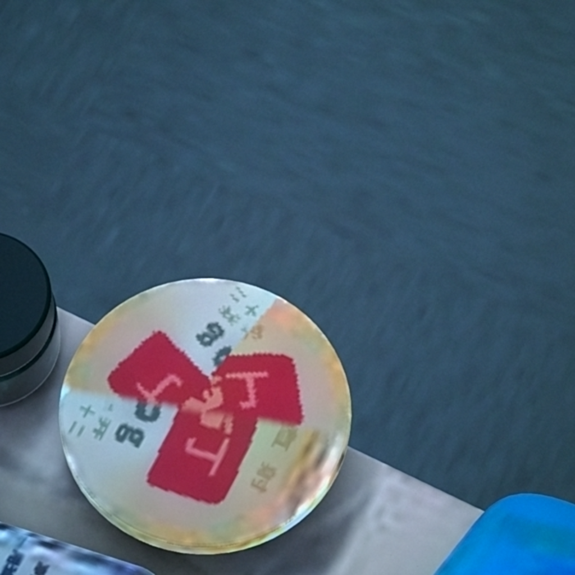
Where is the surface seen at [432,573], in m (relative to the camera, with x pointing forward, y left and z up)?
(0.529, -0.039, -0.076)

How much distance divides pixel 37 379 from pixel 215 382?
2.16 inches

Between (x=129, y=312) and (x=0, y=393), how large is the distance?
0.141ft

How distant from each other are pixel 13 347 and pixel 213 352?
0.171ft

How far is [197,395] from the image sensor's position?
0.517 meters

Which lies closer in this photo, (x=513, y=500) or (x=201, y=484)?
(x=513, y=500)

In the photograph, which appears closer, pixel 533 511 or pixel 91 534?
pixel 533 511

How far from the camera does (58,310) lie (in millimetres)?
562

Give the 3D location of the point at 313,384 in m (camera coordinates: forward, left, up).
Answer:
(0.519, -0.007, -0.025)

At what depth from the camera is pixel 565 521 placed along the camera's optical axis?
462 mm

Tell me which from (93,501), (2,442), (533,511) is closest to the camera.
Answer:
(533,511)

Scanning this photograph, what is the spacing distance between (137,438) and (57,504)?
0.040 meters

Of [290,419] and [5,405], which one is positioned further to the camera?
[5,405]

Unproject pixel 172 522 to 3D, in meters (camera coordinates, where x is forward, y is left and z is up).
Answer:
(0.501, 0.029, -0.059)

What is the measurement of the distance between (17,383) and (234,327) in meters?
0.062

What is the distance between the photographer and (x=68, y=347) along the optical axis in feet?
1.827

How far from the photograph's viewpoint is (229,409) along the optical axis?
1.690 feet

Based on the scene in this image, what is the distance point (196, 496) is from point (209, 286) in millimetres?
60

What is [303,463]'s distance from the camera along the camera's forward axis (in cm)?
50.9

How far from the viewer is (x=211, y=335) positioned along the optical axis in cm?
52.4

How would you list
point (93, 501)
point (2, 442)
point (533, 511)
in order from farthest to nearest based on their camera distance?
point (2, 442), point (93, 501), point (533, 511)

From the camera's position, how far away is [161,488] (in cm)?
50.5

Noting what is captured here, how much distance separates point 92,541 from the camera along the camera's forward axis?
0.531 m
